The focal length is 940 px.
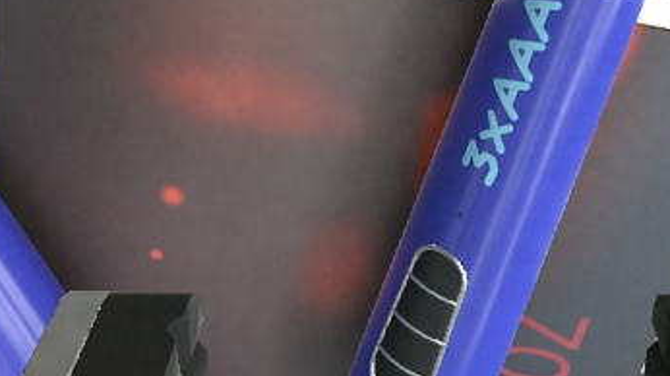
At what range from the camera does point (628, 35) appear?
20.8 centimetres

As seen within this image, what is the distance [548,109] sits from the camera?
211 mm

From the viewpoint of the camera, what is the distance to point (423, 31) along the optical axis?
9.50 inches

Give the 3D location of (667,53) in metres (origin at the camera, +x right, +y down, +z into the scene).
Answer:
(0.087, -0.035, 0.239)

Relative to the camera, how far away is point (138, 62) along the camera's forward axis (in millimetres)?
253

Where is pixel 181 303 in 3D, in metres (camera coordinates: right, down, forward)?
(-0.017, 0.013, 0.108)

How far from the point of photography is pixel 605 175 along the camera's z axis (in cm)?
26.1

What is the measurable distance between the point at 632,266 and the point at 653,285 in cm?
1.0

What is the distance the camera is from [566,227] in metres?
0.271

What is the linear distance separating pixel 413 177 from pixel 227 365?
0.092 meters

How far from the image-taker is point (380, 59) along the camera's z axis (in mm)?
247

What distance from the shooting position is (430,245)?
0.237 m

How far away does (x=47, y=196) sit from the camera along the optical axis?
0.278m

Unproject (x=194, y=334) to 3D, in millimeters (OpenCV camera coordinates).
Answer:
(-16, 17, 111)

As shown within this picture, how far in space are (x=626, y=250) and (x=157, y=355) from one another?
0.202m

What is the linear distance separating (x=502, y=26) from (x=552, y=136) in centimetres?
2.8

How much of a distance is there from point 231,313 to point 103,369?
0.651ft
